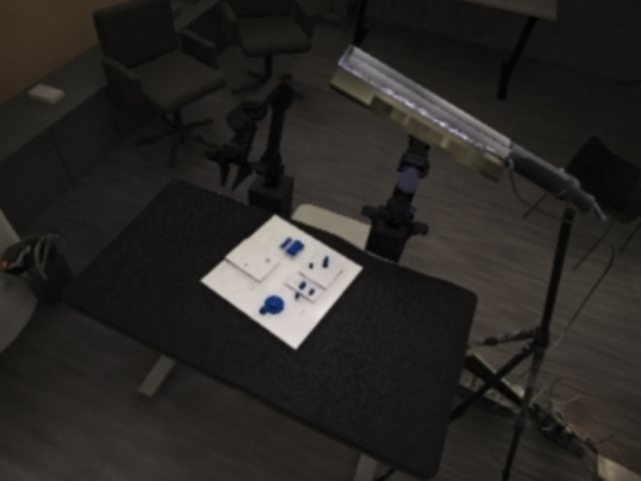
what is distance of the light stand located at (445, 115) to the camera 2.6 feet
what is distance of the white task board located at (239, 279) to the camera 4.6 feet
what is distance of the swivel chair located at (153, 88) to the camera 8.1 feet
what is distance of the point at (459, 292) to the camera 4.8 feet
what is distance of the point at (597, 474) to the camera 6.1 feet
